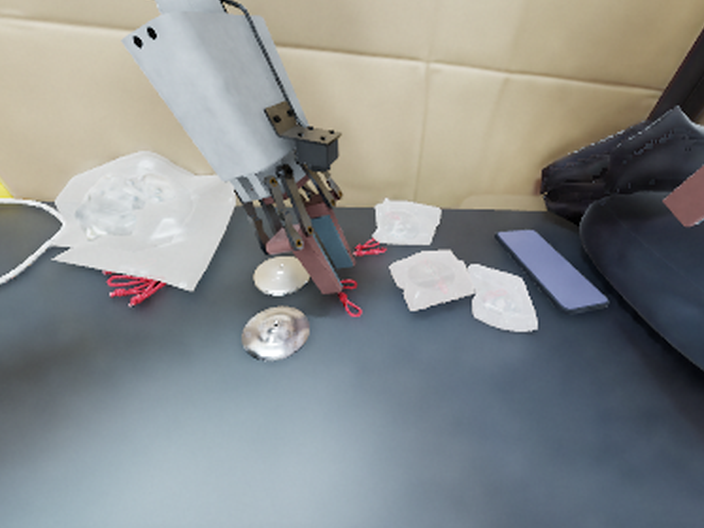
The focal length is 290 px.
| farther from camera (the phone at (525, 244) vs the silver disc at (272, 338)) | The phone |
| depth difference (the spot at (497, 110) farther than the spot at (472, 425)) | 13.4 cm |
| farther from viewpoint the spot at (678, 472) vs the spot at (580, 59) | The spot at (580, 59) |
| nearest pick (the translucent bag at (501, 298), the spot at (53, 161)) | The translucent bag at (501, 298) |
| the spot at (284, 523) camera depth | 17.0 cm |
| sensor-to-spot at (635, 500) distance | 16.0 cm |
